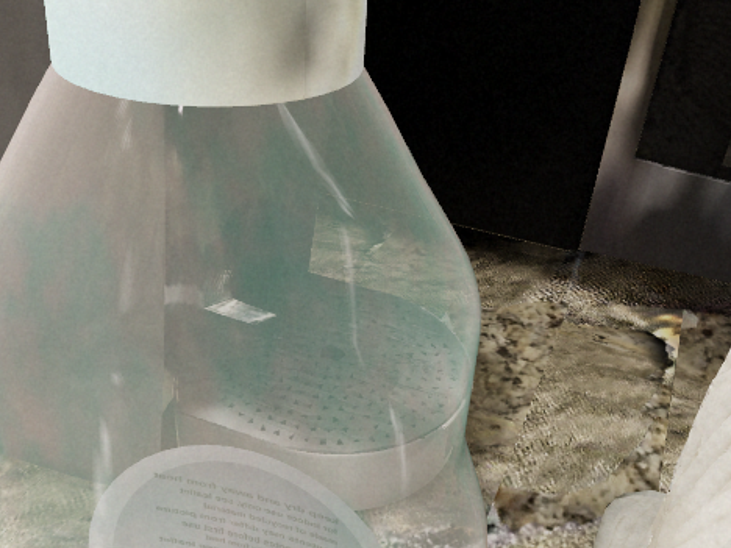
> Can you tell if the surface at (642,122) is closer to the camera than the surface at (667,274)?
yes
> Can you tell if the clear bottle at pixel (289,378) is closer to the camera than the surface at (558,267)?
yes
> Is the surface at (675,250) less than 30 cm from the camera?
no
> What depth would a depth sensor at the camera report for the surface at (419,75) (centimeters)?
44.4
